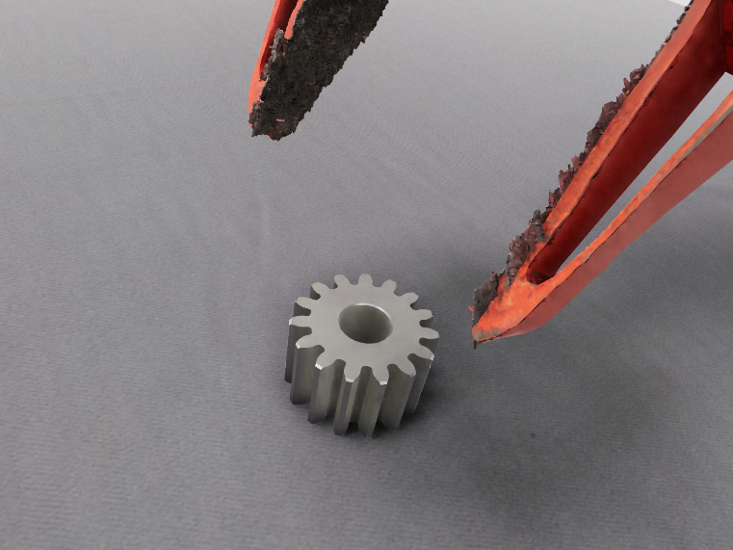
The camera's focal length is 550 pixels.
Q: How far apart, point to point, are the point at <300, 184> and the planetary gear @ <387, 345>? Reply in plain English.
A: The planetary gear @ <387, 345> lies at a distance from the point at <300, 184> of about 4.8 inches.
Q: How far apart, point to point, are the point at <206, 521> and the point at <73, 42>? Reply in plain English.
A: The point at <73, 42> lies at a distance from the point at <206, 521> of about 11.8 inches.
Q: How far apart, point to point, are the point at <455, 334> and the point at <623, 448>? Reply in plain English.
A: The point at <623, 448> lies at a distance from the point at <455, 334> of about 2.5 inches.
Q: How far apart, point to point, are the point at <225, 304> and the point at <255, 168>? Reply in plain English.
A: The point at <255, 168> lies at a distance from the point at <225, 304> of about 3.5 inches.
